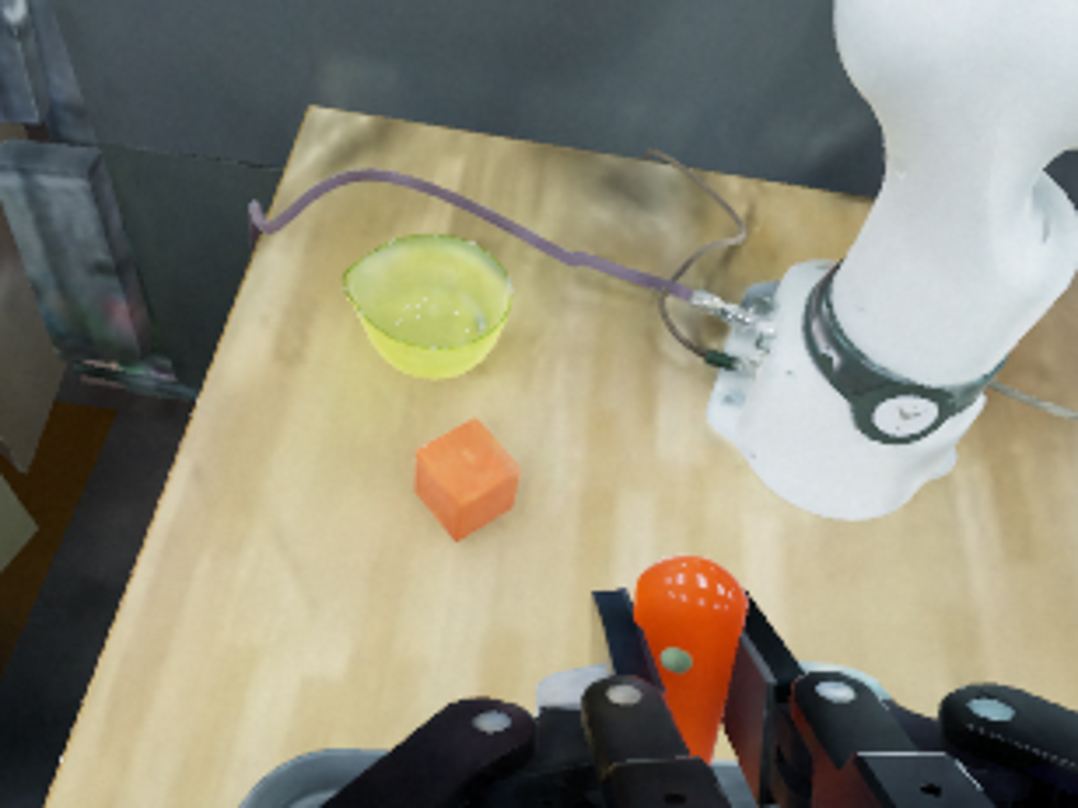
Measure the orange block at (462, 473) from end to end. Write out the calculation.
True span ≈ 6.9 cm
Edges: (434, 437), (497, 517)
Apparent span = √((497 - 434)² + (517 - 437)²) = 102 px
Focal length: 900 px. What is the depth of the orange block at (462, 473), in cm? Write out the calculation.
Depth = focal length · true span / apparent span = 900 · 6.9 / 102 = 60.9 cm
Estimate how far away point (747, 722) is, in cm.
14.3
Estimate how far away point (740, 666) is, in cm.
14.7
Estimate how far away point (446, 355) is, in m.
0.628
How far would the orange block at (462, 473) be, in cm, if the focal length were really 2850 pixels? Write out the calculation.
Depth = focal length · true span / apparent span = 2850 · 6.9 / 102 = 192.8 cm
